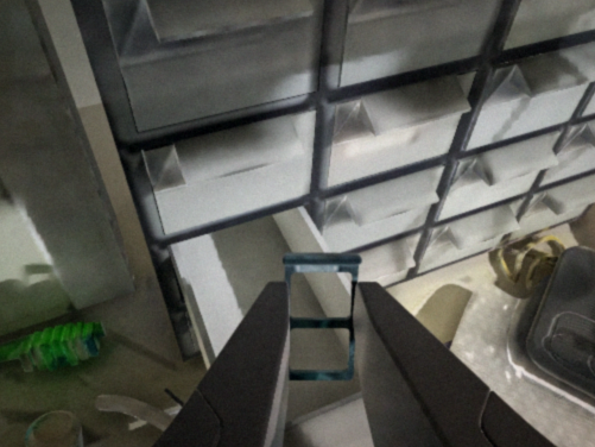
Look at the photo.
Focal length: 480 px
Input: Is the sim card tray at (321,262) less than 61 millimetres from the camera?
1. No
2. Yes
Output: 1.
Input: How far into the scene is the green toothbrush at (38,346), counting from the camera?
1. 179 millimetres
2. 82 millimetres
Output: 1.
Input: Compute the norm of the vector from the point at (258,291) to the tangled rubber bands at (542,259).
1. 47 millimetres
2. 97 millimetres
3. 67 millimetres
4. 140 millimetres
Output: 4.
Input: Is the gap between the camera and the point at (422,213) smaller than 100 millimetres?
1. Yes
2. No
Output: 2.
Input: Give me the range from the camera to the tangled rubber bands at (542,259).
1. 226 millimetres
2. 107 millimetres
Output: 1.
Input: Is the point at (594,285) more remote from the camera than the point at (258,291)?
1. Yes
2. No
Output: 1.
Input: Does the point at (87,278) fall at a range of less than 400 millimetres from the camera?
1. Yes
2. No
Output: 1.
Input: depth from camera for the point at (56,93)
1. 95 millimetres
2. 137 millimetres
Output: 2.
